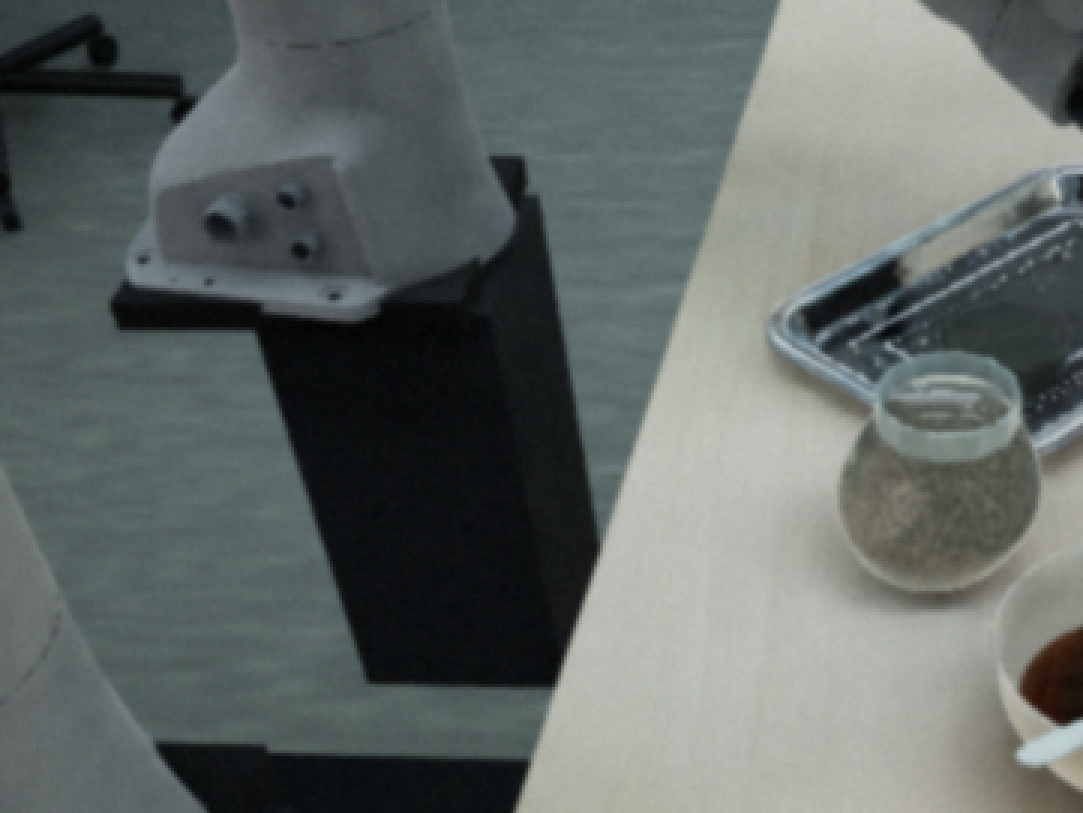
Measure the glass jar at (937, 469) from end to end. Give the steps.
Actual size: about 10.2 cm
Edge pixels: (937, 354), (937, 590)
Size in pixels = 590 - 354 = 236 px
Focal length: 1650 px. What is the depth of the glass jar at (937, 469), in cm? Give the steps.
Distance = focal length * actual size / size in pixels = 1650 * 10.2 / 236 = 71.3 cm
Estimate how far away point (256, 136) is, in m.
0.883
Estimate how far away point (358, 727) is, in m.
1.679
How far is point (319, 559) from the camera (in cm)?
188.4
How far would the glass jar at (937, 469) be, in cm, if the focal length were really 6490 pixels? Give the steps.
Distance = focal length * actual size / size in pixels = 6490 * 10.2 / 236 = 280.5 cm
